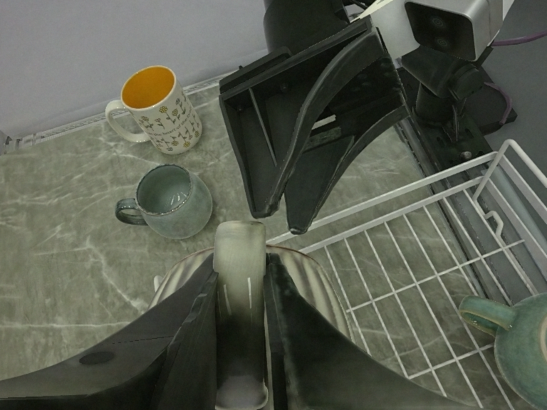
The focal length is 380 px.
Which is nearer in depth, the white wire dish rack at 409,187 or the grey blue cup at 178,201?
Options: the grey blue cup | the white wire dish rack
the white wire dish rack
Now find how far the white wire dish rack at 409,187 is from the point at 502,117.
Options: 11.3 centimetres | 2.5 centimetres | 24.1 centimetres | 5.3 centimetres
24.1 centimetres
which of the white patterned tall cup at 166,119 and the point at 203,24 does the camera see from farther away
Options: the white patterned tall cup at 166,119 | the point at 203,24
the point at 203,24
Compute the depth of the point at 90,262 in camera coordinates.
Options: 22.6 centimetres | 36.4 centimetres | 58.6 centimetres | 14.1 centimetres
58.6 centimetres
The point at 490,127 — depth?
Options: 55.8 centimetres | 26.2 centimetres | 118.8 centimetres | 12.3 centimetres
55.8 centimetres
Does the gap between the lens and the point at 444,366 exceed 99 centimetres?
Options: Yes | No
No
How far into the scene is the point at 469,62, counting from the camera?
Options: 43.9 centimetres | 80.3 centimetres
43.9 centimetres
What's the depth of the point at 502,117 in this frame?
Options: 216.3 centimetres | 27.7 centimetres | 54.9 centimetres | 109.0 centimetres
54.9 centimetres
